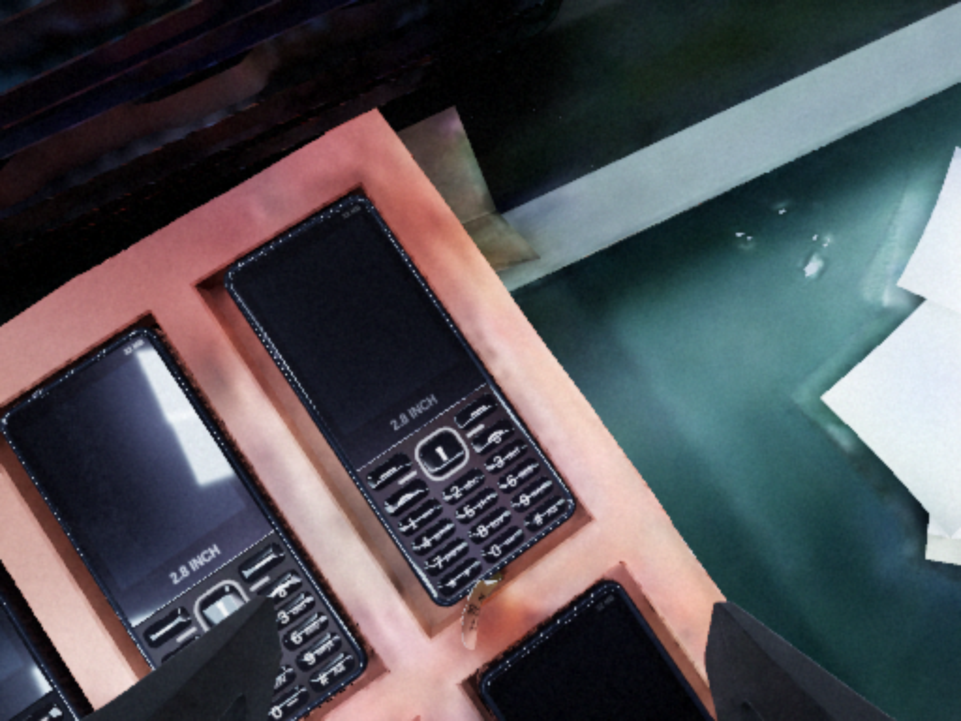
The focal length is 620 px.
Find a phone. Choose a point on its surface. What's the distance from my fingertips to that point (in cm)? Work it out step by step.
Where the fingertips would meet: pixel (491, 627), depth ≈ 10.6 cm
Phone: pixel (359, 346), depth ≈ 19.6 cm
Ahead = object depth - fingertip depth = 19.6 - 10.6 = 9.0 cm
Right of the fingertips ≈ -4.0 cm
Down from the fingertips ≈ -5.0 cm
Distance = √(ahead² + right² + down²) = √(9.0² + (-4.0)² + (-5.0)²) = 11.0 cm
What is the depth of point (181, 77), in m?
0.243
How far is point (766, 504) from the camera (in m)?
0.312
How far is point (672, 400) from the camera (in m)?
0.316
